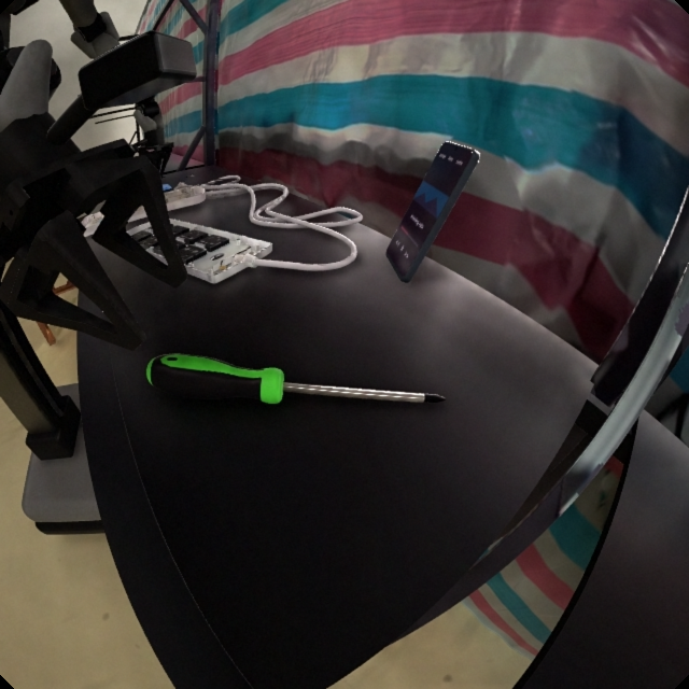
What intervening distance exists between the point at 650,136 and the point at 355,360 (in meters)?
0.313

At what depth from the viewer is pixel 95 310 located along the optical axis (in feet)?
0.876

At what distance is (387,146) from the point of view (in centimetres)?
38.3

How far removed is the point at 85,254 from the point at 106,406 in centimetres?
12.4

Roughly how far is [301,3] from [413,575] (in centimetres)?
70.9

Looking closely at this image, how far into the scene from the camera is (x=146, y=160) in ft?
0.519

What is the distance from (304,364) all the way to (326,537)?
125 mm

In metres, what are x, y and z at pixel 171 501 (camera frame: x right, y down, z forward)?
(-0.093, 0.084, 0.146)

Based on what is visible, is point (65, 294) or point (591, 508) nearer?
point (591, 508)

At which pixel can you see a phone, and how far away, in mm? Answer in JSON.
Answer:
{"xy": [418, 237], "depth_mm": 320}

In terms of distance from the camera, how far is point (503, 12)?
0.571 ft

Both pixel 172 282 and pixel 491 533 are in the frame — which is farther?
pixel 172 282

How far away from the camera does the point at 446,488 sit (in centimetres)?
16.8

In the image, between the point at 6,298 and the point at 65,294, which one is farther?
the point at 65,294

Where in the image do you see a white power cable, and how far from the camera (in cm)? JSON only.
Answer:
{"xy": [278, 221], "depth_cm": 45.2}

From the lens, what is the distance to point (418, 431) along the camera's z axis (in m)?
0.198

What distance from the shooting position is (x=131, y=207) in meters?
0.164

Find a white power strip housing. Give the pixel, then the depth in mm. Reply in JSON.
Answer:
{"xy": [188, 197], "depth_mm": 495}

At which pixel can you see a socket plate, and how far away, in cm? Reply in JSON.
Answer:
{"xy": [200, 254], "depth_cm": 35.2}

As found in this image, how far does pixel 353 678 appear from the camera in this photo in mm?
474

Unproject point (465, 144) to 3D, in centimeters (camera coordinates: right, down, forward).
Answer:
(13.3, -22.0, 29.9)
